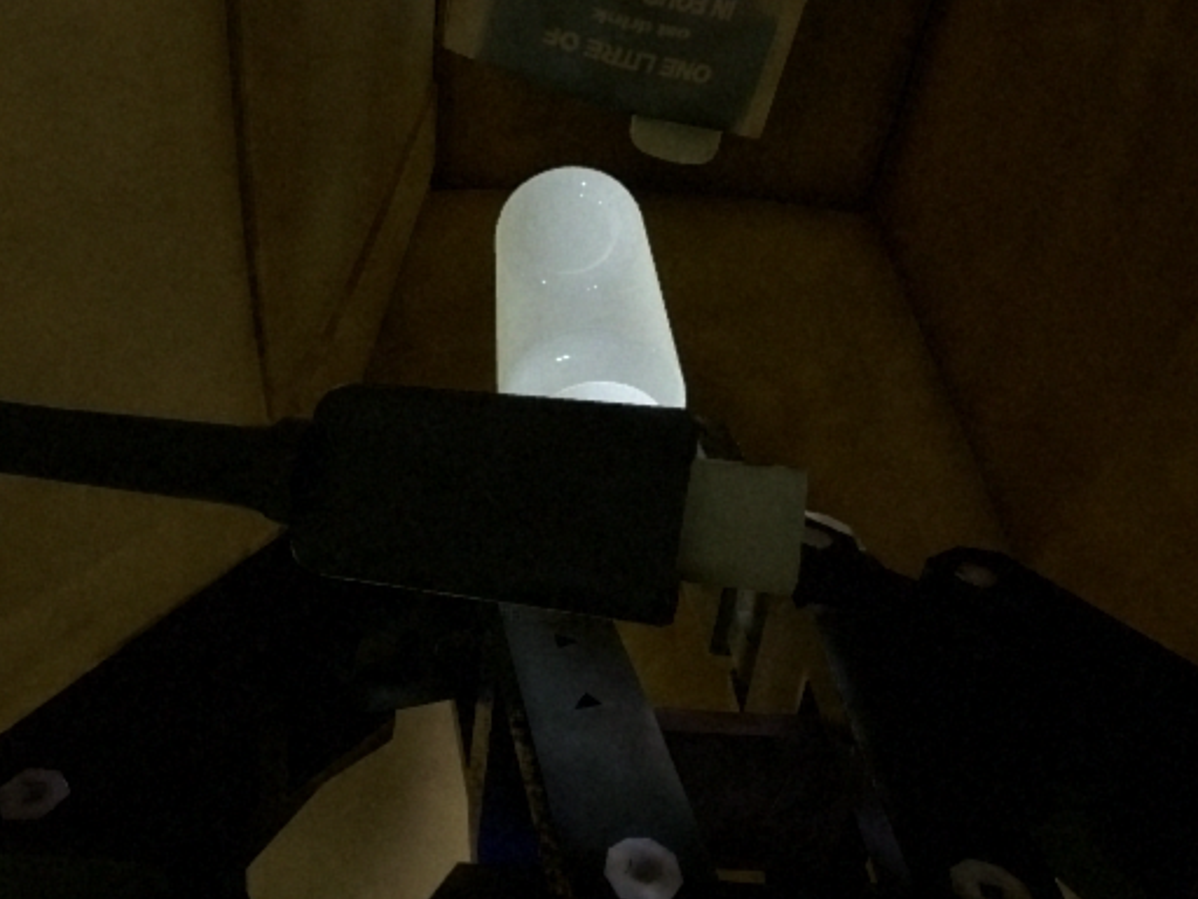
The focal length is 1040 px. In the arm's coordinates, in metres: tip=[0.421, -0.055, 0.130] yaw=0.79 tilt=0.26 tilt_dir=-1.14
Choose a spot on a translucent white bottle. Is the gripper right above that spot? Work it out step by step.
Translucent white bottle: at (569, 298)
Spot straight below the gripper: (597, 239)
Offset right in the image ≈ -0.008 m
Offset up in the image ≈ 0.017 m (measured in the arm's xy plane; from this camera angle, the point appears below the landing spot)
Image right, in the arm's axes = (cos(yaw), sin(yaw)) = (cos(0.79), sin(0.79)) = (0.704, 0.710)
Image up, in the arm's axes = (-sin(yaw), cos(yaw)) = (-0.710, 0.704)
Move = offset right · image right + offset up · image up = -0.008 · (0.704, 0.710) + 0.017 · (-0.710, 0.704) = (-0.018, 0.006) m
Goal = tip + move = (0.421, -0.055) + (-0.018, 0.006) = (0.403, -0.049) m
Distance to move = √((-0.018)² + 0.006²) = 0.019 m
Lined up (within 0.02 m)? 0.019 < 0.02, so yes
